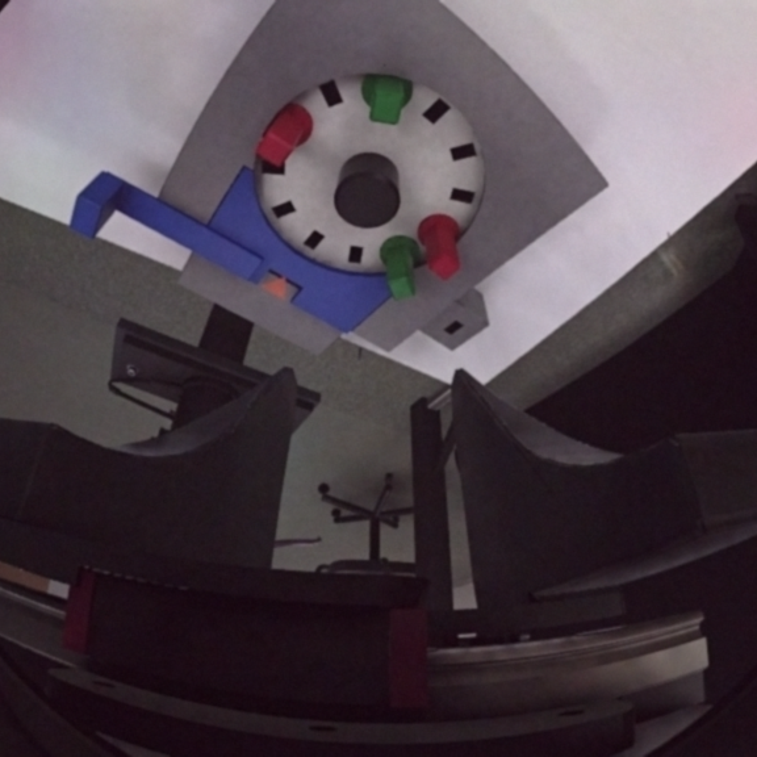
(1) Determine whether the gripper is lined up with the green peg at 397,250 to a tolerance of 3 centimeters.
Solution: no
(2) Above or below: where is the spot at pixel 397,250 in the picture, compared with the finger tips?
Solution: above
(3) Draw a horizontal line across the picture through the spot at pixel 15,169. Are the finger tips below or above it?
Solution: below
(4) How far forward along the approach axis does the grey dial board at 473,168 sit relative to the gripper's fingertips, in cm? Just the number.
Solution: 13.3
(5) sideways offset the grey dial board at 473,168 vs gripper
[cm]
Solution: 5.1 to the right
